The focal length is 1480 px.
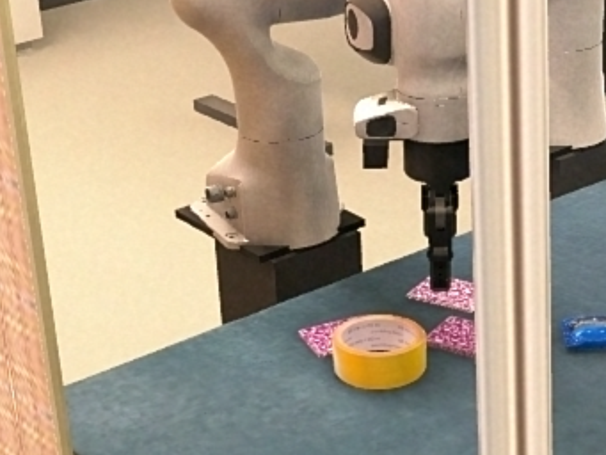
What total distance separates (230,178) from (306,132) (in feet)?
0.416

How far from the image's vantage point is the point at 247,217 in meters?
1.900

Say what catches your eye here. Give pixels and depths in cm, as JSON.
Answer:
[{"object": "blue snack packet", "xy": [578, 333], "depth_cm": 163.6}, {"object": "tape roll", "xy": [356, 342], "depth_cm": 164.1}]

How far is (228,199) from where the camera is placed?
6.392 feet

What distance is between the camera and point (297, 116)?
72.93 inches

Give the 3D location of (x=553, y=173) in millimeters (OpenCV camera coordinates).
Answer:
(359, -77, 2163)

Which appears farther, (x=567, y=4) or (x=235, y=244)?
(x=567, y=4)

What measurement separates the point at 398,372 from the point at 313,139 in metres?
0.416

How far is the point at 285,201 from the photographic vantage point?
188.9cm

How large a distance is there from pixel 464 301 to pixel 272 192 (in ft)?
0.975

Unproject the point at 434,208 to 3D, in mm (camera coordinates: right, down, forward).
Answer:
(133, -19, 1518)

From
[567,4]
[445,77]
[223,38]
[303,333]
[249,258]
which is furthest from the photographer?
[567,4]

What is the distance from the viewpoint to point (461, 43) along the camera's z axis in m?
1.473

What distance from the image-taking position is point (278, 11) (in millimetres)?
1802

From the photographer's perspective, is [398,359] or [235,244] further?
[235,244]

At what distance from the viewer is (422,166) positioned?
1.534 metres

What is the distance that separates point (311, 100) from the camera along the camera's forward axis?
185.9 centimetres

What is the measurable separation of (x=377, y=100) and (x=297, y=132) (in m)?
0.319
